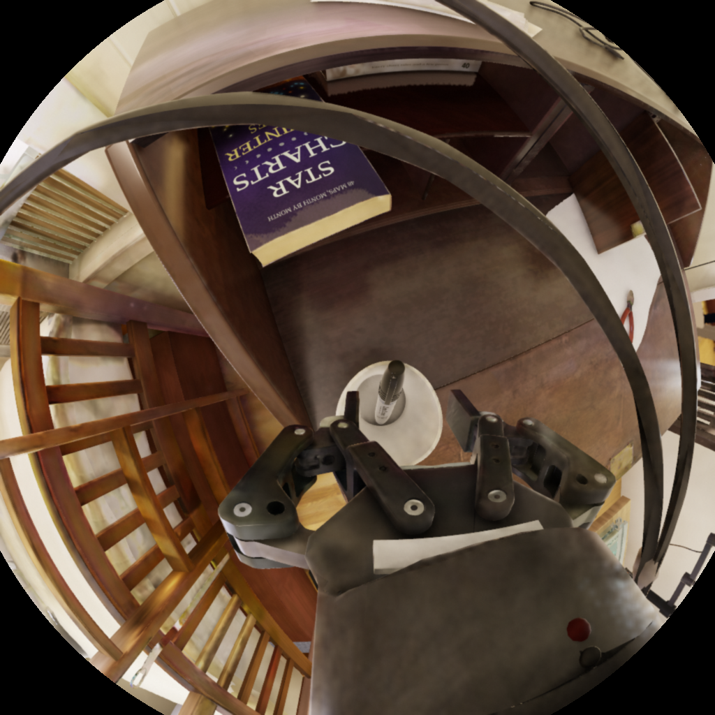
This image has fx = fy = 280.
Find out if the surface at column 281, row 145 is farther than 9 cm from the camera Yes.
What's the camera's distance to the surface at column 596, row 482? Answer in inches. 2.6 in.
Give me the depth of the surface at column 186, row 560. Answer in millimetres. 416 mm.
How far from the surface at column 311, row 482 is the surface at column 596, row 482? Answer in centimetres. 11.7 cm.
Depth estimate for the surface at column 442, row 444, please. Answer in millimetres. 337 mm.
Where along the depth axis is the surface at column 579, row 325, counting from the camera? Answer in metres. 0.335 m.
